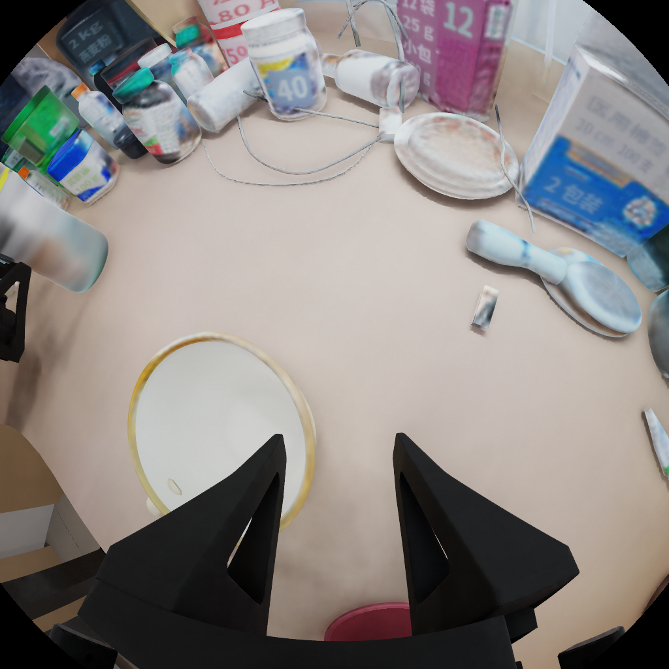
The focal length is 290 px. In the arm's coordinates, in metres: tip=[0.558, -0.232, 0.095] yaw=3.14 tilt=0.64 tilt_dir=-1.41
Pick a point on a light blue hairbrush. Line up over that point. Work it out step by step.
Light blue hairbrush: at (615, 314)
Spot straight below the gripper: (352, 428)
Offset right in the picture ~ 0.185 m
Offset up in the picture ~ 0.059 m
Picture right, in the arm's axes = (cos(yaw), sin(yaw)) = (cos(3.14), sin(3.14)) = (-1.000, 0.002)
Picture up, in the arm's axes = (-sin(yaw), cos(yaw)) = (-0.002, -1.000)
Move = offset right * picture right + offset up * picture up = 0.185 * (-1.000, 0.002) + 0.059 * (-0.002, -1.000) = (-0.185, -0.059) m
New position = tip + move = (0.558, -0.232) + (-0.185, -0.059) = (0.373, -0.291) m
Distance to move = sqrt((-0.185)**2 + (-0.059)**2) = 0.194 m
Lined up already (within 0.02 m)? 0.194 >= 0.02, so no
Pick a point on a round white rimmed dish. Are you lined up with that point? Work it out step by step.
Round white rimmed dish: at (451, 164)
Spot straight below the gripper: (352, 428)
Offset right in the picture ~ 0.081 m
Offset up in the picture ~ 0.183 m
Picture right, in the arm's axes = (cos(yaw), sin(yaw)) = (cos(3.14), sin(3.14)) = (-1.000, 0.002)
Picture up, in the arm's axes = (-sin(yaw), cos(yaw)) = (-0.002, -1.000)
Move = offset right * picture right + offset up * picture up = 0.081 * (-1.000, 0.002) + 0.183 * (-0.002, -1.000) = (-0.081, -0.183) m
New position = tip + move = (0.558, -0.232) + (-0.081, -0.183) = (0.477, -0.415) m
Distance to move = sqrt((-0.081)**2 + (-0.183)**2) = 0.200 m
Lined up (within 0.02 m)? 0.200 >= 0.02, so no
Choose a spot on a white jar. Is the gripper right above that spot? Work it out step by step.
White jar: at (83, 186)
Spot straight below the gripper: (352, 428)
Offset right in the picture ~ -0.323 m
Offset up in the picture ~ 0.252 m
Picture right, in the arm's axes = (cos(yaw), sin(yaw)) = (cos(3.14), sin(3.14)) = (-1.000, 0.002)
Picture up, in the arm's axes = (-sin(yaw), cos(yaw)) = (-0.002, -1.000)
Move = offset right * picture right + offset up * picture up = -0.323 * (-1.000, 0.002) + 0.252 * (-0.002, -1.000) = (0.322, -0.253) m
New position = tip + move = (0.558, -0.232) + (0.322, -0.253) = (0.880, -0.485) m
Distance to move = sqrt(0.322**2 + (-0.253)**2) = 0.410 m
Lined up (within 0.02 m)? 0.410 >= 0.02, so no
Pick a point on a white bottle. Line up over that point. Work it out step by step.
White bottle: at (280, 58)
Spot straight below the gripper: (352, 428)
Offset right in the picture ~ -0.042 m
Offset up in the picture ~ 0.272 m
Picture right, in the arm's axes = (cos(yaw), sin(yaw)) = (cos(3.14), sin(3.14)) = (-1.000, 0.002)
Picture up, in the arm's axes = (-sin(yaw), cos(yaw)) = (-0.002, -1.000)
Move = offset right * picture right + offset up * picture up = -0.042 * (-1.000, 0.002) + 0.272 * (-0.002, -1.000) = (0.041, -0.272) m
New position = tip + move = (0.558, -0.232) + (0.041, -0.272) = (0.599, -0.504) m
Distance to move = sqrt(0.041**2 + (-0.272)**2) = 0.275 m
Lined up already (within 0.02 m)? 0.275 >= 0.02, so no
